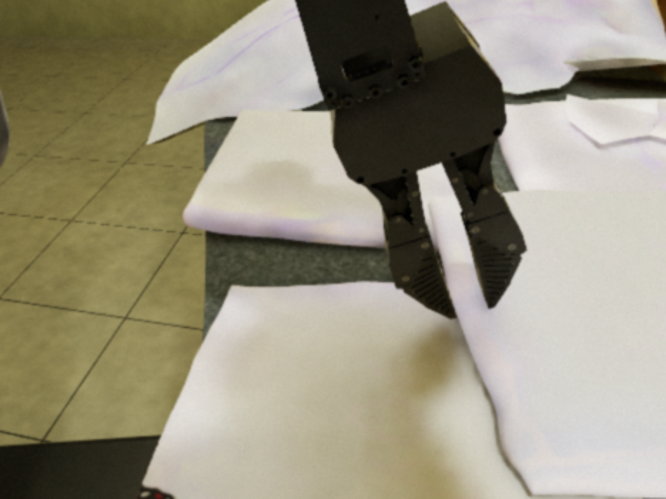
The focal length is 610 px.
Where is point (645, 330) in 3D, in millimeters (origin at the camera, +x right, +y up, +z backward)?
(196, -52, -409)

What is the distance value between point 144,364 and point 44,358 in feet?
0.855

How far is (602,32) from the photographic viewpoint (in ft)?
2.428

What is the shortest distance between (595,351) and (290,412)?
189mm

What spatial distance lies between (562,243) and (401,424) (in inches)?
7.78

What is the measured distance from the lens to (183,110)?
0.786 meters

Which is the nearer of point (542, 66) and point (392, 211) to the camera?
point (392, 211)

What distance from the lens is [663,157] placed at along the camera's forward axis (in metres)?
0.614

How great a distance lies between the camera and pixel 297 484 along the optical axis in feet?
1.088

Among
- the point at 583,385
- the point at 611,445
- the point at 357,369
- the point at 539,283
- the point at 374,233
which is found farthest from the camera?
the point at 374,233

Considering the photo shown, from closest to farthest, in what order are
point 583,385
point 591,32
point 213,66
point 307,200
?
point 583,385, point 307,200, point 591,32, point 213,66

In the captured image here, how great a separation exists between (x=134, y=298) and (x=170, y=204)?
1.581 ft

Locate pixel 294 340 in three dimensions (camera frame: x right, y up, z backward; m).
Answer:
(-0.028, -0.063, -0.421)

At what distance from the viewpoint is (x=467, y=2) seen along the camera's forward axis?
2.512 ft

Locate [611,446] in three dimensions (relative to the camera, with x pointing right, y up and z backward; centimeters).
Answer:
(14.4, -10.4, -33.3)

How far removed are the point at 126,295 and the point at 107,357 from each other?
0.765ft

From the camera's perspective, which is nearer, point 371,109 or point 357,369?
point 371,109

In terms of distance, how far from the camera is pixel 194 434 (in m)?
0.360

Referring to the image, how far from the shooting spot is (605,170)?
60.3 cm

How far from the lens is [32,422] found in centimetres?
128.1

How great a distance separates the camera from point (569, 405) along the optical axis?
353 millimetres

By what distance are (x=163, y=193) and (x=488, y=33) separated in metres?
1.522

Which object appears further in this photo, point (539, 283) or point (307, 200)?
point (307, 200)
